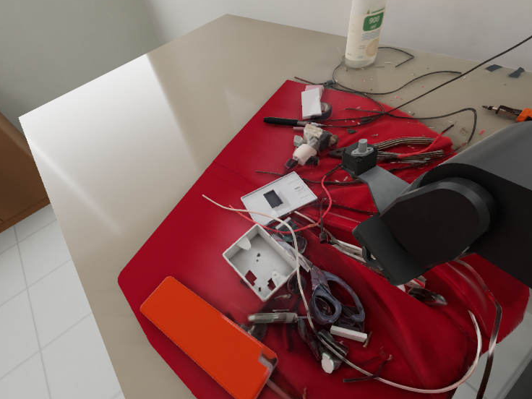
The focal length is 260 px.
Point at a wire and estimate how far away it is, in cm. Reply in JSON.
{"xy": [483, 388], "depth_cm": 28.0}
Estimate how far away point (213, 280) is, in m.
0.460
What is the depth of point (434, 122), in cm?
58.4
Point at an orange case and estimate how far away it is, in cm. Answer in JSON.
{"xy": [222, 341], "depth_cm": 37.1}
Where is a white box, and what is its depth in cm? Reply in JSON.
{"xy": [251, 249], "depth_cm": 44.8}
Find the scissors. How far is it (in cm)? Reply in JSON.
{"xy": [324, 289], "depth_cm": 39.4}
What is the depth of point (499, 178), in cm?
13.4
